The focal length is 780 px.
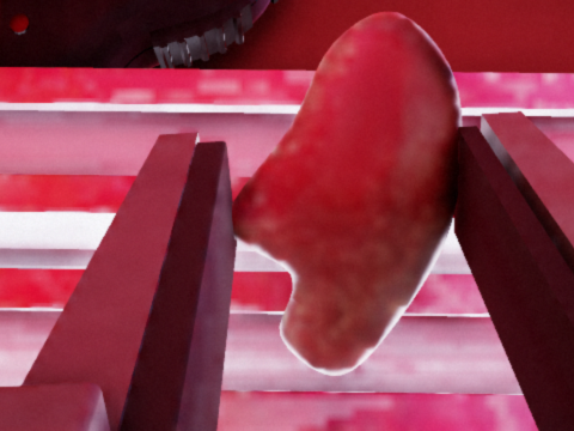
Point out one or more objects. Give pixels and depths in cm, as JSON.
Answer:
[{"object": "garlic clove", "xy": [367, 186], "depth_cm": 7.8}]

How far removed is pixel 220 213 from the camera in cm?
7.1

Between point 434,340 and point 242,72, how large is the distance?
0.056 meters

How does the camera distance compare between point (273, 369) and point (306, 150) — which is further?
point (273, 369)

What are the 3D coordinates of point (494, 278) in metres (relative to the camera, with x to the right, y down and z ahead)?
(0.018, 0.005, 0.068)

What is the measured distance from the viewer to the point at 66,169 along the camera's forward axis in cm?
13.9

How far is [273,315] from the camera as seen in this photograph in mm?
135

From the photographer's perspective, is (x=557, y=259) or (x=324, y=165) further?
(x=324, y=165)

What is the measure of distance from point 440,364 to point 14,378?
2.86 inches

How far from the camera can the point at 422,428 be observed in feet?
0.388

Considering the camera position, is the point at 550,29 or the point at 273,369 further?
the point at 550,29

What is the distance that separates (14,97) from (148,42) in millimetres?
38

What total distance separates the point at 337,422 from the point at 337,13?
0.329ft

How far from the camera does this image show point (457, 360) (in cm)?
13.3

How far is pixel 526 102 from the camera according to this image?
0.421ft

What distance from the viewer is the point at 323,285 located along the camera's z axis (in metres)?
0.080

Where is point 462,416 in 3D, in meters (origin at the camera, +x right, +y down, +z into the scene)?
(0.027, 0.030, 0.119)

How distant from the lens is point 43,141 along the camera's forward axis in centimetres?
14.0
